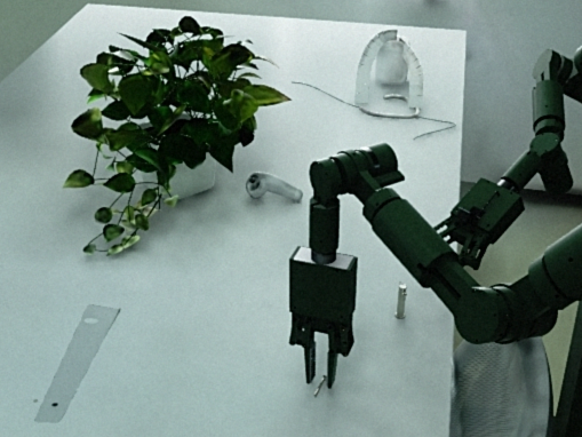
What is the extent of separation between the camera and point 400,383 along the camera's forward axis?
59.96 inches

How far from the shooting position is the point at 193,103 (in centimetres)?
185.8

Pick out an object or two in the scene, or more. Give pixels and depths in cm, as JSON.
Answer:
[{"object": "green plant", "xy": [167, 164], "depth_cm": 185.3}, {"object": "flat grey strip", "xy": [57, 404], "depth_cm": 147.4}]

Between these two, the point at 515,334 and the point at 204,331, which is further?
the point at 204,331

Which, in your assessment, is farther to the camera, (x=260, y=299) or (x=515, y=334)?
(x=260, y=299)

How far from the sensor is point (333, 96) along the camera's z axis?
250.1 cm

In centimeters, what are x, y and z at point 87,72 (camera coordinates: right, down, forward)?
(-38.4, -27.6, 187.3)

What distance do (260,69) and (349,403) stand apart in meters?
1.377

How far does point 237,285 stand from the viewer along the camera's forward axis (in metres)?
1.758

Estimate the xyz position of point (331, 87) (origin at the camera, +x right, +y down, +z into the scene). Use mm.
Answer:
(106, -344, 2561)

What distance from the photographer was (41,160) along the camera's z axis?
2.171 metres

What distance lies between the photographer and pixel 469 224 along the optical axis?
171.0cm

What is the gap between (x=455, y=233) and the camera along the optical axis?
170.9cm

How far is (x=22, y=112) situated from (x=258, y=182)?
0.720 metres

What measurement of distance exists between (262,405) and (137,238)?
0.512 meters

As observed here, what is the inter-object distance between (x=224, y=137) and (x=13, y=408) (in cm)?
68.8

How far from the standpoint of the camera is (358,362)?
61.80 inches

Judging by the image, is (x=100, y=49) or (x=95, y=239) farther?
(x=100, y=49)
